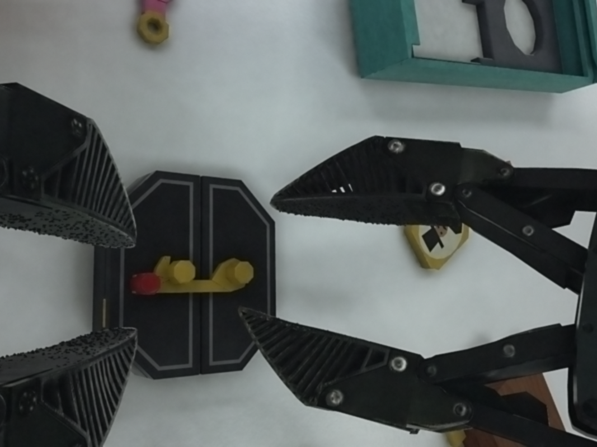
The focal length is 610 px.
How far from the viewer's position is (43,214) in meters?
0.15

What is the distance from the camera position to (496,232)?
216 mm

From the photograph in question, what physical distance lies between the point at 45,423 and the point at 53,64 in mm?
167

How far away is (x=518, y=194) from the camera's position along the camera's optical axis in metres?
0.22

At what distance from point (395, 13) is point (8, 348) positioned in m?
0.24

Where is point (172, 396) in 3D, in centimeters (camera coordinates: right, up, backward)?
(-5.5, -7.6, -26.6)

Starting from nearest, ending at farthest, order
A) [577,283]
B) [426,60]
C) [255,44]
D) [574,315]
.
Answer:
[577,283]
[255,44]
[426,60]
[574,315]

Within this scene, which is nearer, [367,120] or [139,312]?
[139,312]

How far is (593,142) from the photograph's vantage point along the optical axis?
508 millimetres

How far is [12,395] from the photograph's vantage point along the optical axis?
12.3 cm

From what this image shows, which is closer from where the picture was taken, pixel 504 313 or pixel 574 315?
pixel 504 313

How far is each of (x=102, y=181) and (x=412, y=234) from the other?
224 mm

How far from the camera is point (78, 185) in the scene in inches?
5.97

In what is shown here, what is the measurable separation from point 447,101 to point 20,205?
317 mm

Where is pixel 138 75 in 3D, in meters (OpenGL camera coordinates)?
(-0.071, 0.066, -0.272)

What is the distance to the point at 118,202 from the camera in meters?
0.18

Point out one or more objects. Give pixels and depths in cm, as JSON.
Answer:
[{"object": "lady tag", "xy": [151, 8], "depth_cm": 27.4}]

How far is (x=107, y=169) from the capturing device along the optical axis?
0.17m
